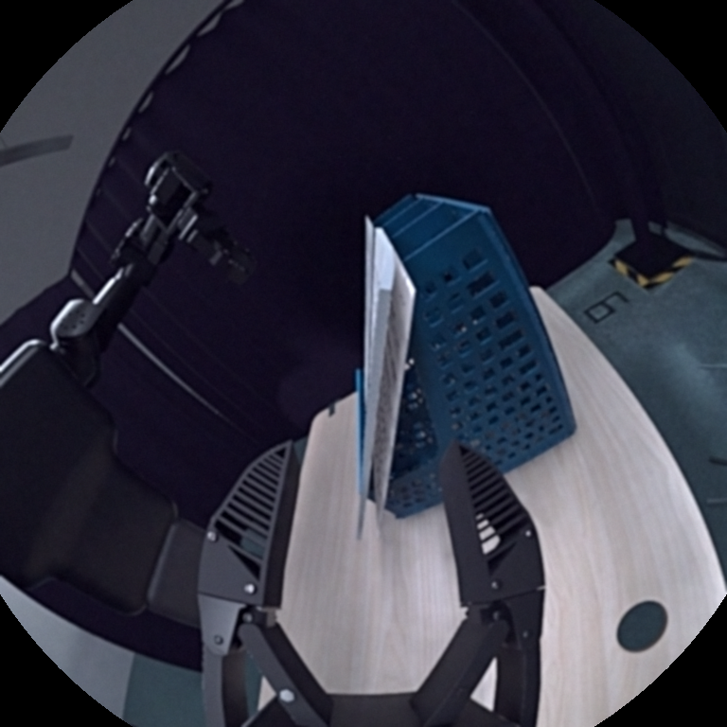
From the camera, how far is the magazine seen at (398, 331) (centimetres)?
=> The camera is 16.4 centimetres from the magazine seen at (398, 331).
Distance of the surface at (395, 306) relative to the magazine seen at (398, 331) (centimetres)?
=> That's roughly 2.1 centimetres.
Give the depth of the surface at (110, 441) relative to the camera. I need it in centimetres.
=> Somewhere near 32.6 centimetres.
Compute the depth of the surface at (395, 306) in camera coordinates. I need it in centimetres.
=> 17.6 centimetres.
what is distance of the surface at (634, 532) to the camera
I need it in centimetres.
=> Around 16.0 centimetres.
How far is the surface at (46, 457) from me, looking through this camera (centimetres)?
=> The camera is 21.4 centimetres from the surface at (46, 457).
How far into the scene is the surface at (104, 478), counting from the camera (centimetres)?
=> The camera is 29.3 centimetres from the surface at (104, 478).
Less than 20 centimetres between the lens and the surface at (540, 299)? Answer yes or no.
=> No.
